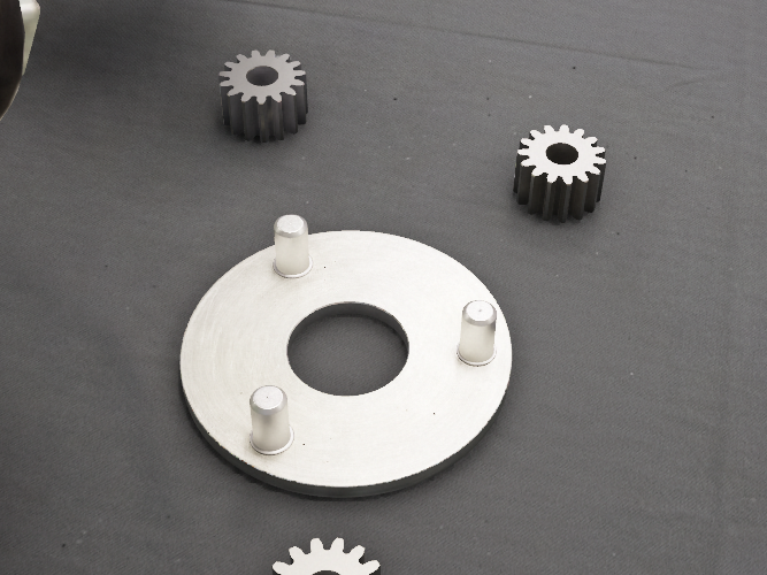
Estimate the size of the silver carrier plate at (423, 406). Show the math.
Actual size ~ 13.7 cm
Opposite edges: (185, 330), (505, 397)
Apparent size = sqrt((505 - 185)**2 + (397 - 330)**2) = 327 px
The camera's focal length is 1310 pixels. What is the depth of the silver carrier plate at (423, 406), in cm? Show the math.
Distance = focal length * actual size / apparent size = 1310 * 13.7 / 327 = 54.9 cm
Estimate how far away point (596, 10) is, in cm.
74.2
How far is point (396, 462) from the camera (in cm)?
50.9
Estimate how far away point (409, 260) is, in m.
0.585
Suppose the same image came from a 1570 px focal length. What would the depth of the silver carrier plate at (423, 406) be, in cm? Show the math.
Distance = focal length * actual size / apparent size = 1570 * 13.7 / 327 = 65.8 cm
